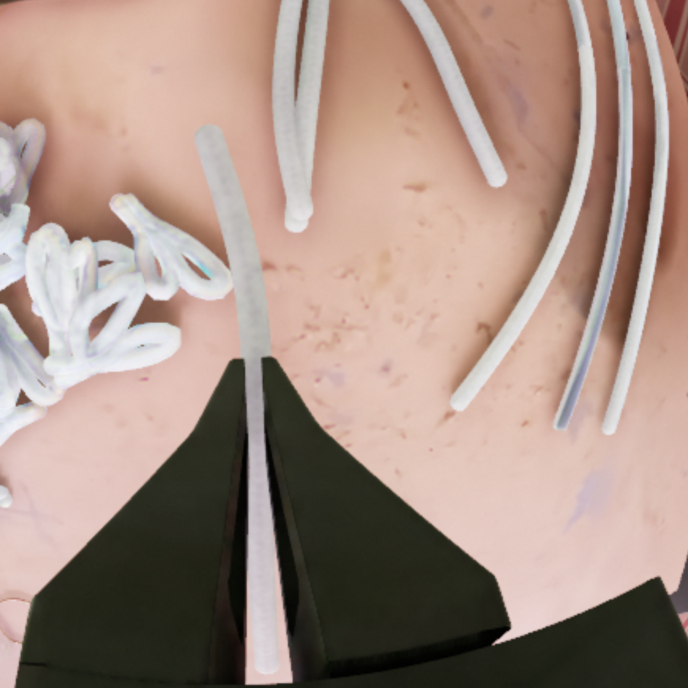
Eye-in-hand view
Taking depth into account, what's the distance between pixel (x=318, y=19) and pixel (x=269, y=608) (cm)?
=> 18.0 cm.
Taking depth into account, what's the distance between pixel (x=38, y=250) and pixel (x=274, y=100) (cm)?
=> 8.7 cm.
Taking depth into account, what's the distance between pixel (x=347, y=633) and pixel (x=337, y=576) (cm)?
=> 0.8 cm.
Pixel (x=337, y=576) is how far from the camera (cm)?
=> 4.8 cm.
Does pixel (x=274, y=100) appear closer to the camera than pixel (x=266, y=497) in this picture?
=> No.
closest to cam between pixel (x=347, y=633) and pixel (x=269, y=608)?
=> Pixel (x=347, y=633).
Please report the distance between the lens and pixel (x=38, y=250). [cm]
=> 11.4 cm.
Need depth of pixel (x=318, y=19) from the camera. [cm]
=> 13.0 cm.
